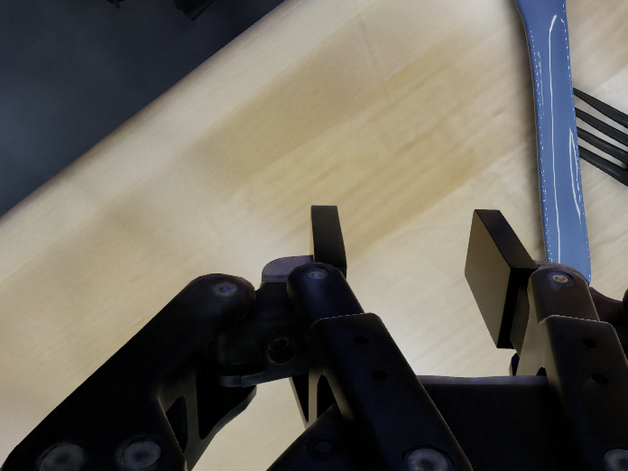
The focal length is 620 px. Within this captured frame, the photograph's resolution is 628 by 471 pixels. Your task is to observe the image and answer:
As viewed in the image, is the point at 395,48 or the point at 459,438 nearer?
the point at 459,438

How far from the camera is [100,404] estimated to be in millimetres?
93

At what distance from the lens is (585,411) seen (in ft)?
0.287

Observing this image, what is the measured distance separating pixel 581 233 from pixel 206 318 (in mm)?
195

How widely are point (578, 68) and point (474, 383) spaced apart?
18.8 centimetres

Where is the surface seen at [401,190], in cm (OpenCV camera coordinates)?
(3.6, -1.8, 25.5)

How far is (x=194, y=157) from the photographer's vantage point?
24.6 cm

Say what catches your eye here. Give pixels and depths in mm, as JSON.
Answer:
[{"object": "blue plastic utensil", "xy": [558, 231], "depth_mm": 257}]

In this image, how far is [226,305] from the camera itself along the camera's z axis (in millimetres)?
117

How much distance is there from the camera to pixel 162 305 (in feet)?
0.848

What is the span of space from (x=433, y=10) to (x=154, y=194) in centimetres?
13.1

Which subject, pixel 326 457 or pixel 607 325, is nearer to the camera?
pixel 326 457

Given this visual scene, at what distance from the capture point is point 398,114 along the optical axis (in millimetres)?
248

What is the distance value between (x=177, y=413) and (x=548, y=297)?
74mm

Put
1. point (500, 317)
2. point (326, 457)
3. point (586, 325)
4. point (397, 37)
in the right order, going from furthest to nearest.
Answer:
1. point (397, 37)
2. point (500, 317)
3. point (586, 325)
4. point (326, 457)

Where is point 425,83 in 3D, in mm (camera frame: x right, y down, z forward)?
(44, -60, 246)

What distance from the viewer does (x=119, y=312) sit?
0.258 metres

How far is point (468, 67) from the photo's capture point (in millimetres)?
246
